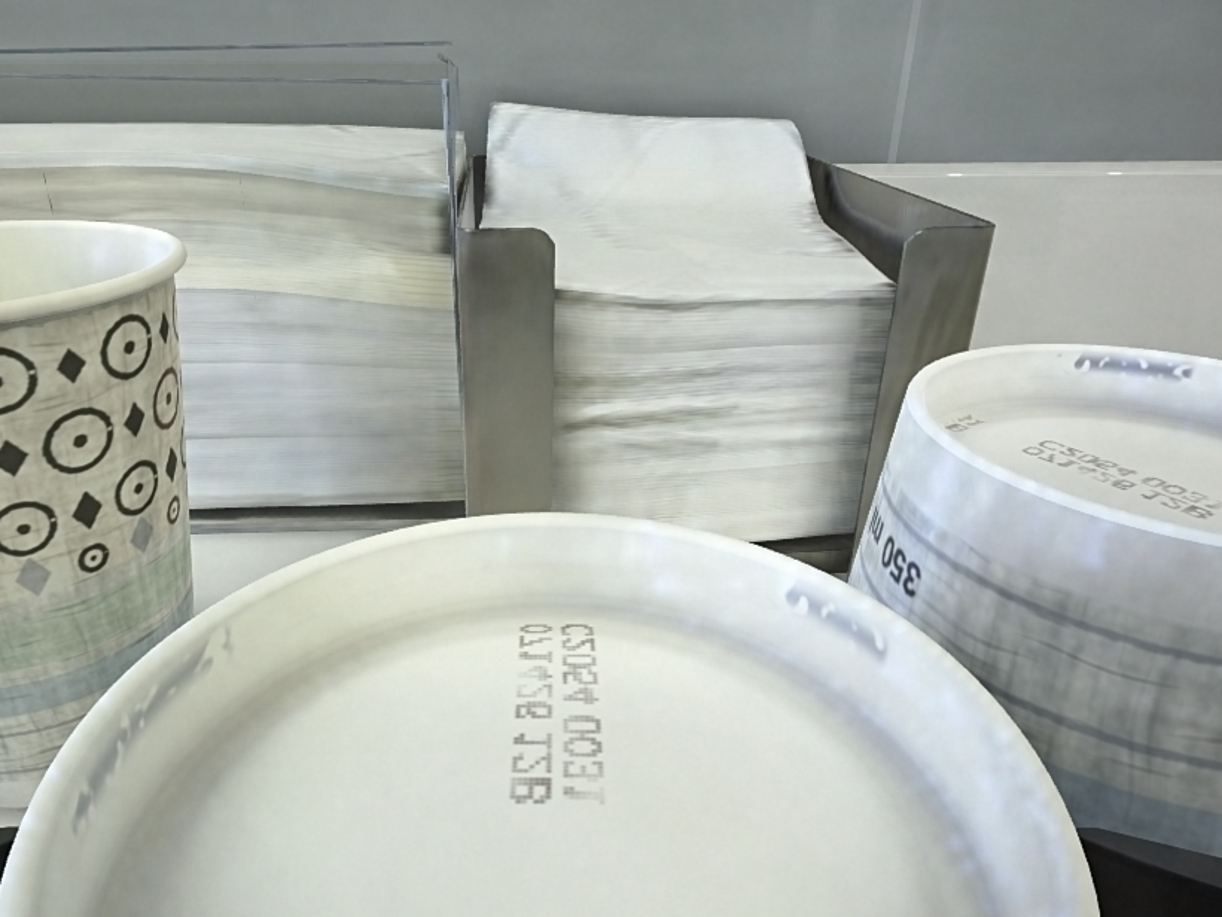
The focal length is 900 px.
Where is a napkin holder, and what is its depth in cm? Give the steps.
Pixel: (520, 483)
Edges: (460, 336), (553, 333)
Apparent size = √((553 − 460)² + (336 − 333)²) = 93 px
Real size ≈ 2.5 cm
Depth = focal length × real size ÷ apparent size = 900 × 2.5 ÷ 93 = 24.2 cm
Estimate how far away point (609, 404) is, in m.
0.263
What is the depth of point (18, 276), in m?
0.217
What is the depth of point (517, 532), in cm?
8.1
